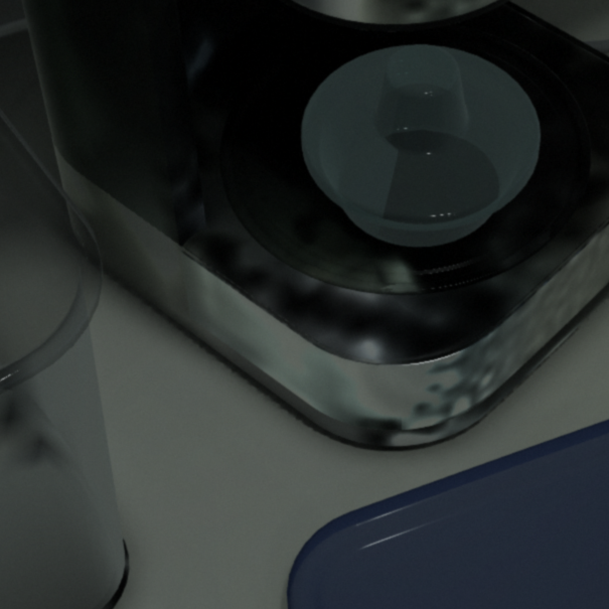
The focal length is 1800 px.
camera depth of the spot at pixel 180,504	53.1 centimetres
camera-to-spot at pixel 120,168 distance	52.5 centimetres
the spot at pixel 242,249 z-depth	52.9 centimetres
